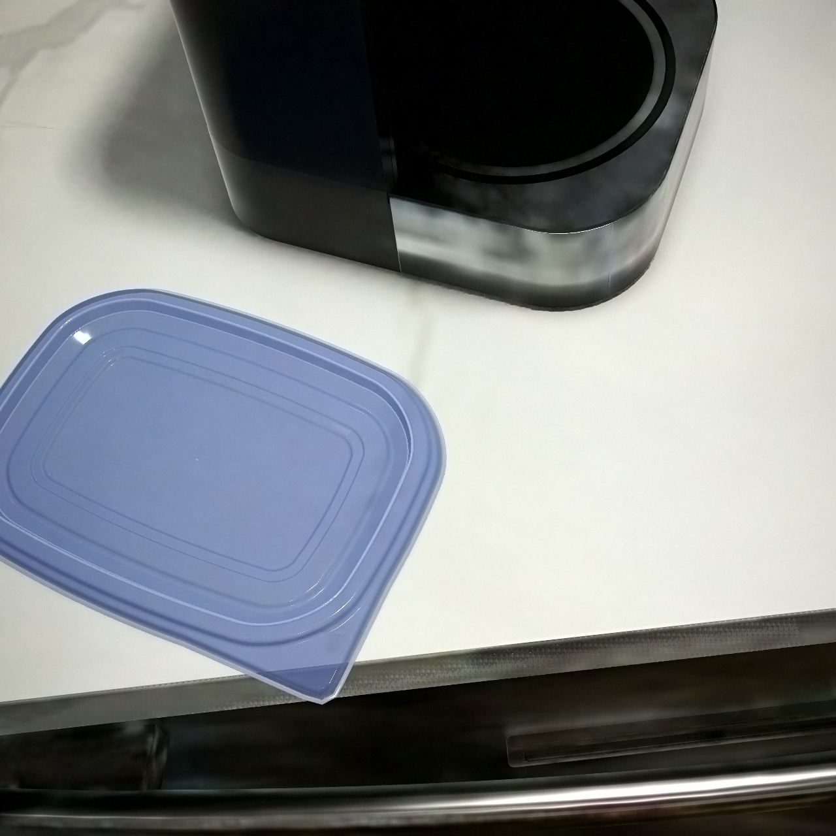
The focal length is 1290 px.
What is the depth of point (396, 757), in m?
0.561
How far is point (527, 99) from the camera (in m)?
0.455
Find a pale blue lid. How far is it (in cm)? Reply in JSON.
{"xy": [284, 477], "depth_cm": 43.4}
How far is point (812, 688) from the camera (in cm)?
52.8
